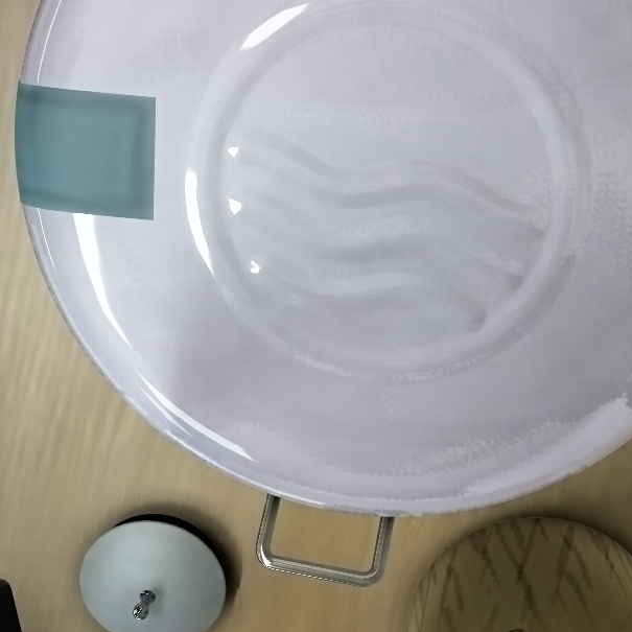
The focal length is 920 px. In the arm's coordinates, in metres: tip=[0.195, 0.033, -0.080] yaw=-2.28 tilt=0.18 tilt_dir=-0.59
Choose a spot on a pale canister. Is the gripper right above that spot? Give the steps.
Pale canister: pixel (415, 283)
Spot straight below the gripper: (432, 489)
Gap right in the image ~ -0.003 m
Gap up in the image ~ 0.028 m
Image right, in the arm's axes = (cos(yaw), sin(yaw)) = (cos(-2.28), sin(-2.28)) = (-0.651, -0.759)
Image up, in the arm's axes = (-sin(yaw), cos(yaw)) = (0.759, -0.651)
Move = gap right * image right + gap up * image up = -0.003 * (-0.651, -0.759) + 0.028 * (0.759, -0.651) = (0.023, -0.016) m
Target = tip + move = (0.195, 0.033) + (0.023, -0.016) = (0.218, 0.017) m
Distance to move = sqrt(0.023**2 + (-0.016)**2) = 0.028 m
Lined up (within 0.02 m)? 0.028 >= 0.02, so no
